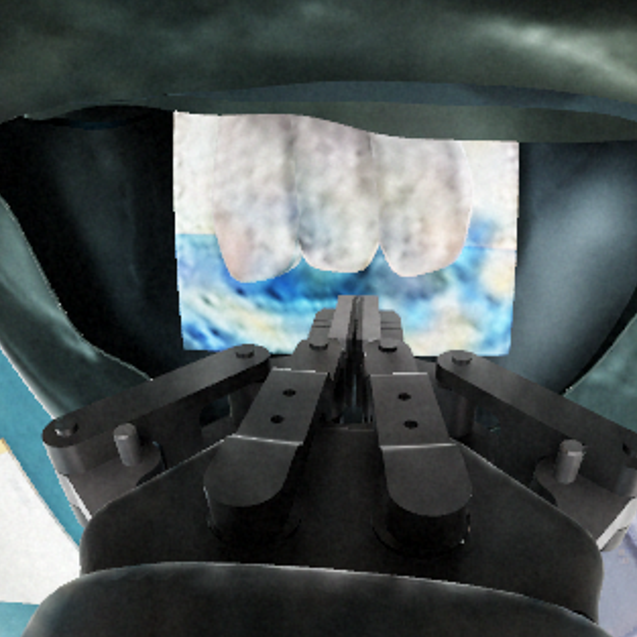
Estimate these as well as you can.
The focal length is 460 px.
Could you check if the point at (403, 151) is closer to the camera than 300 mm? Yes
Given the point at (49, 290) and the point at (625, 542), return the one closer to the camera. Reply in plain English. The nearer one is the point at (49, 290).
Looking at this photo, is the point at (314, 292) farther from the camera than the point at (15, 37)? Yes
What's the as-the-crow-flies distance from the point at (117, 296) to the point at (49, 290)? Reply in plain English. About 50 mm.
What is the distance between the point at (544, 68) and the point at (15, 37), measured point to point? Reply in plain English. Just about 125 mm.
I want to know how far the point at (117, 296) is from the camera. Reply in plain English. I'd estimate 199 mm.
